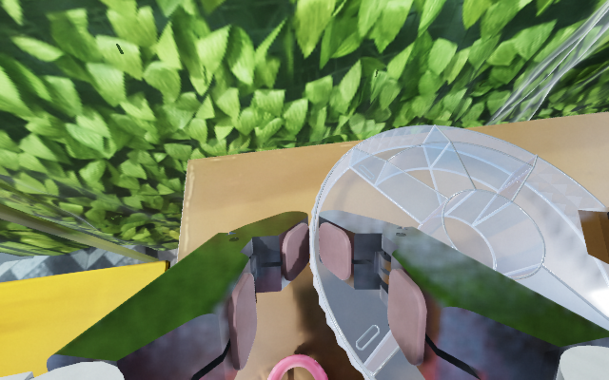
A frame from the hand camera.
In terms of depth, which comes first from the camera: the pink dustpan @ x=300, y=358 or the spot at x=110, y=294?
pink dustpan @ x=300, y=358
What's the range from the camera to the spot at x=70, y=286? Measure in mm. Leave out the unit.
288
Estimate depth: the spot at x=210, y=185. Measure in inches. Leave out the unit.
9.9
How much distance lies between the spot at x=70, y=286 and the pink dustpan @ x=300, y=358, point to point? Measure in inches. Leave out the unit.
12.5
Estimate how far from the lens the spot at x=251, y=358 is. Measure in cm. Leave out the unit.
17.7
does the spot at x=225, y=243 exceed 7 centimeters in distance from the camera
yes
